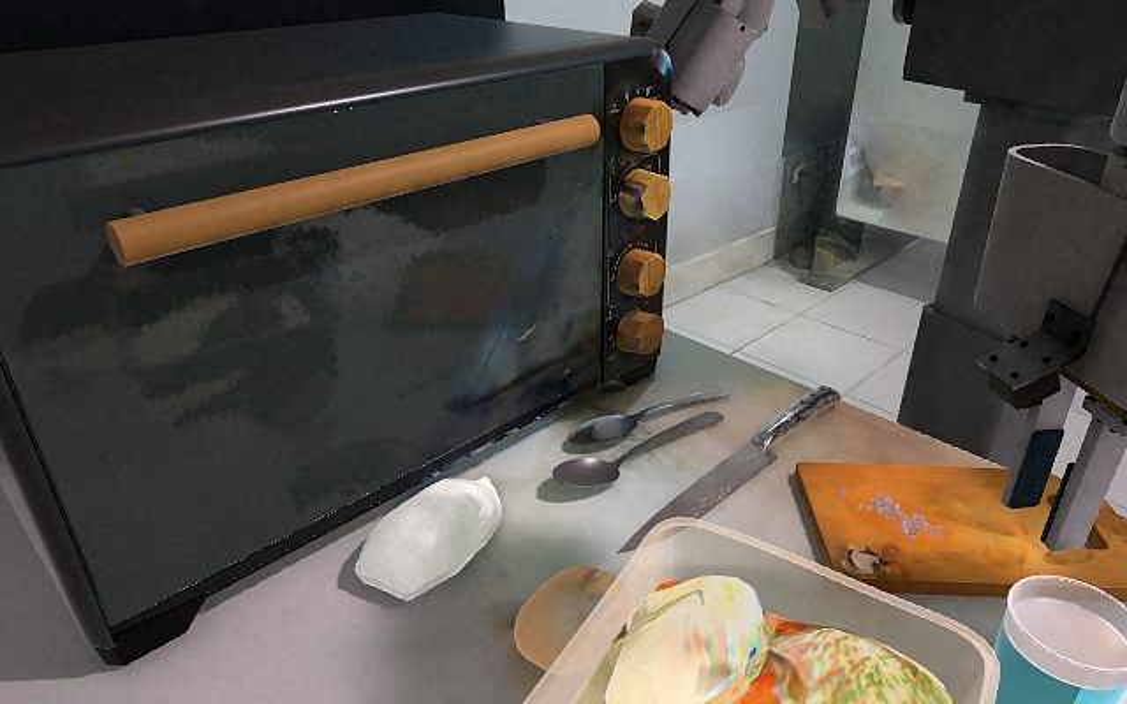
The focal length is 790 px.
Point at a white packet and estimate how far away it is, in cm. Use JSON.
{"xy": [414, 565], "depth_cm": 54.6}
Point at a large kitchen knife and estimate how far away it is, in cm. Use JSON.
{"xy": [726, 470], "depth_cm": 67.4}
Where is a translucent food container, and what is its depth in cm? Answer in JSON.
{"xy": [756, 565], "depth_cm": 48.5}
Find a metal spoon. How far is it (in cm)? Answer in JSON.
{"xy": [601, 476], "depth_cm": 67.5}
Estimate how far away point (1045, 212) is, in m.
0.386
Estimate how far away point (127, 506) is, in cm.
46.9
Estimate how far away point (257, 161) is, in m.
0.453
